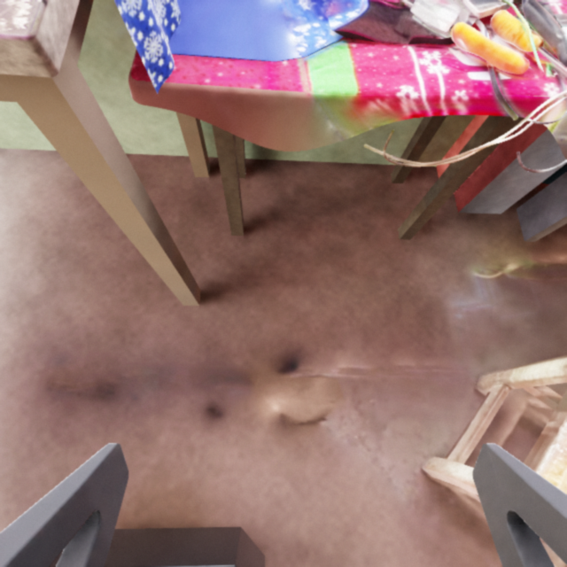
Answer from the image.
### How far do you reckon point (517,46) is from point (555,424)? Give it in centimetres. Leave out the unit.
66.2

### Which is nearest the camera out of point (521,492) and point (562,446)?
point (521,492)

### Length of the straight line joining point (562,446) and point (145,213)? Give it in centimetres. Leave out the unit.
81.5

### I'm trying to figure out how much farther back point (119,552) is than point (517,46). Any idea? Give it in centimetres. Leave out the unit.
19.2

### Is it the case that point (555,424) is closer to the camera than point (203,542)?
Yep.

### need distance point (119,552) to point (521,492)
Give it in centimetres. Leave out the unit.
90.0

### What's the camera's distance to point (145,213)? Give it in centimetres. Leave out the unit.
57.3

